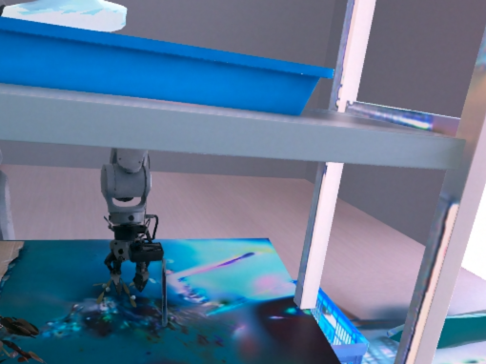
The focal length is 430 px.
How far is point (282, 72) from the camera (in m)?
0.558
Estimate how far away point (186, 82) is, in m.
0.529
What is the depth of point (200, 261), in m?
1.198
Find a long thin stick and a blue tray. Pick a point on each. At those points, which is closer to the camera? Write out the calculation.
Long thin stick: pixel (163, 296), depth ~ 96.8 cm
Blue tray: pixel (74, 53), depth ~ 47.7 cm
Compare the depths: 47.7 < 96.8
Closer: blue tray
